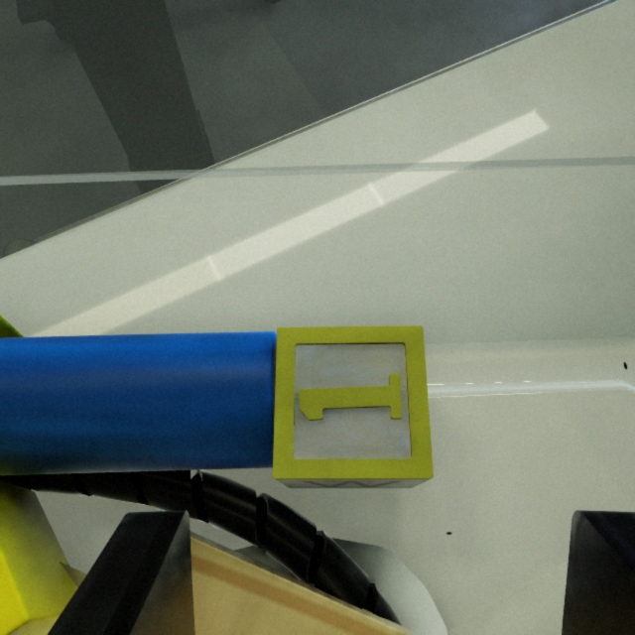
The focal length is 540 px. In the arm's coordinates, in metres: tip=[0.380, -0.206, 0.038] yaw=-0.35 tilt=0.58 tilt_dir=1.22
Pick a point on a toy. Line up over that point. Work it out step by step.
Toy: pixel (337, 405)
Where the gripper would land: (352, 557)
Offset right in the picture ≈ -0.004 m
Offset up in the picture ≈ 0.026 m
Picture right, in the arm's axes = (cos(yaw), sin(yaw)) = (cos(-0.35), sin(-0.35)) = (0.939, -0.343)
Picture up, in the arm's axes = (-sin(yaw), cos(yaw)) = (0.343, 0.939)
Move = offset right * picture right + offset up * picture up = -0.004 * (0.939, -0.343) + 0.026 * (0.343, 0.939) = (0.005, 0.026) m
New position = tip + move = (0.380, -0.206) + (0.005, 0.026) = (0.385, -0.180) m
Length of the move = sqrt(0.005^2 + 0.026^2) = 0.026 m
Lined up before the move (within 0.02 m)? 0.026 >= 0.02, so no
